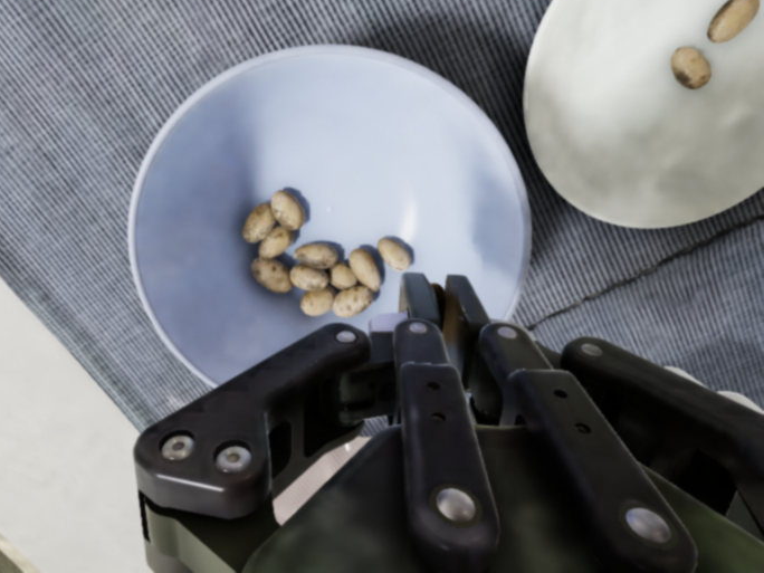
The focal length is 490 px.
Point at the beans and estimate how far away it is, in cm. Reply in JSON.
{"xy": [743, 8], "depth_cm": 20.6}
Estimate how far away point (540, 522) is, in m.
0.074
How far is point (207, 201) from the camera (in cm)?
22.6
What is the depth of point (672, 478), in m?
0.103
